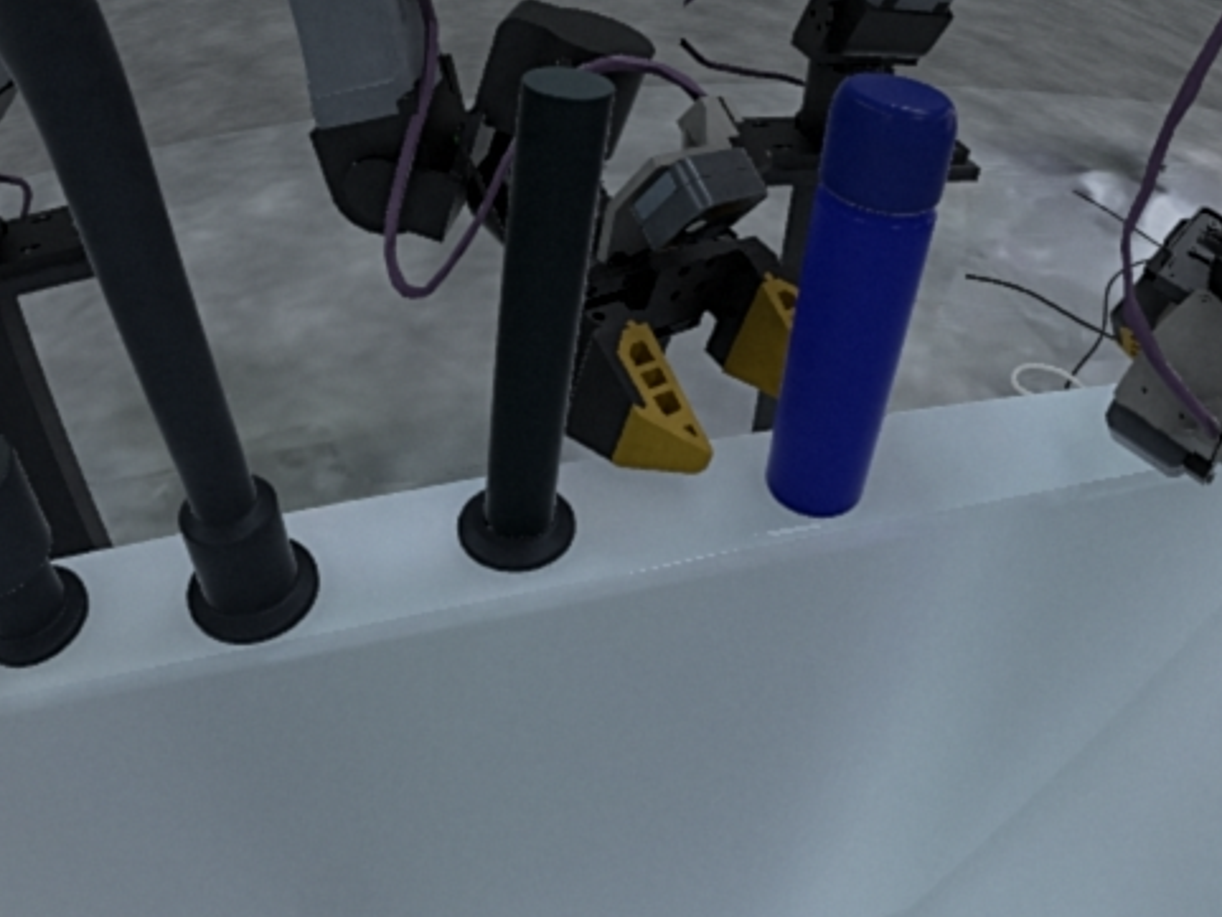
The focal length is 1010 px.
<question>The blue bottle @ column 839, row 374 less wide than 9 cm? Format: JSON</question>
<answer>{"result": true}</answer>
